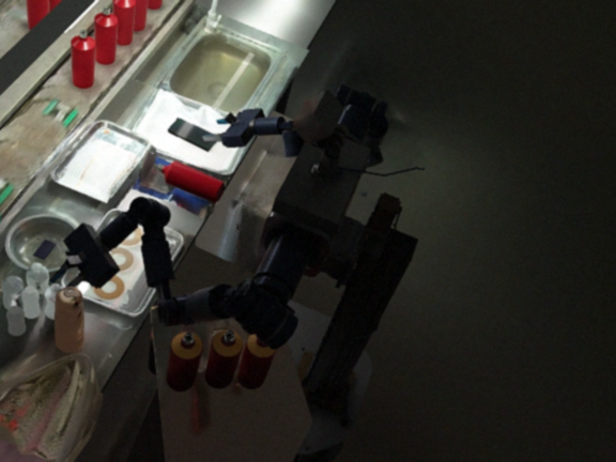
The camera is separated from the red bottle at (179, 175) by 2.5 m.
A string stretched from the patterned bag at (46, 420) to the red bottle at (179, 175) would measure 0.9 m.
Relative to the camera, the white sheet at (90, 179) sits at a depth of 2.4 m.
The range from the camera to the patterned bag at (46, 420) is 1.9 m.
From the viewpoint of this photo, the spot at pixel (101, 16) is 2.7 m away.
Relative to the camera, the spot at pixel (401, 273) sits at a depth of 2.1 m.
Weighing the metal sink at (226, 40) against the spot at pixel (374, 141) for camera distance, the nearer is the spot at pixel (374, 141).
